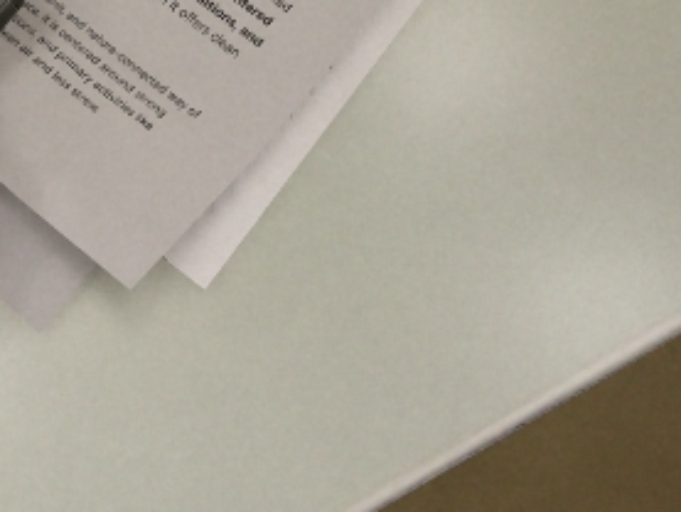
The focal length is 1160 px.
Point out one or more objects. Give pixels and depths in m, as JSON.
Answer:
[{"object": "white sheet", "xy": [237, 215], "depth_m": 0.463}]

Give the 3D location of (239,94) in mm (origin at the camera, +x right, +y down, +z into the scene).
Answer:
(-41, -65, 464)

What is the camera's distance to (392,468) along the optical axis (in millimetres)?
452

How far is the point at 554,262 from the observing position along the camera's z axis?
46.3cm

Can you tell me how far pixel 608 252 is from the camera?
0.463 m

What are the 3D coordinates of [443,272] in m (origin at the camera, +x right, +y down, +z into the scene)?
(0.039, 0.006, 0.462)

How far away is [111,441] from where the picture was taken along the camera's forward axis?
0.453 metres

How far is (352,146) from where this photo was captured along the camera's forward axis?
1.540ft

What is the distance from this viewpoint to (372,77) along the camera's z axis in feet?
1.553

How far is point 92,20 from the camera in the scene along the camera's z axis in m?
0.467

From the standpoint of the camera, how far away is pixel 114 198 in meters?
0.440
